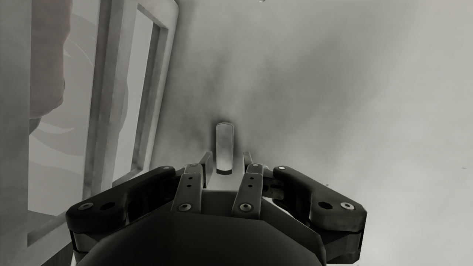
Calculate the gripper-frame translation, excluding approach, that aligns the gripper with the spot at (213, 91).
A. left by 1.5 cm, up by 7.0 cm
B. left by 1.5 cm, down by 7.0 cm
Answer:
A
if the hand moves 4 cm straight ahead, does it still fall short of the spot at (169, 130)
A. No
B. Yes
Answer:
A
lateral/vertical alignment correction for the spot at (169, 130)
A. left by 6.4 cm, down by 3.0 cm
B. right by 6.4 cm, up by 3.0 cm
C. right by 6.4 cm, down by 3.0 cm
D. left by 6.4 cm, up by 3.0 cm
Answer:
D
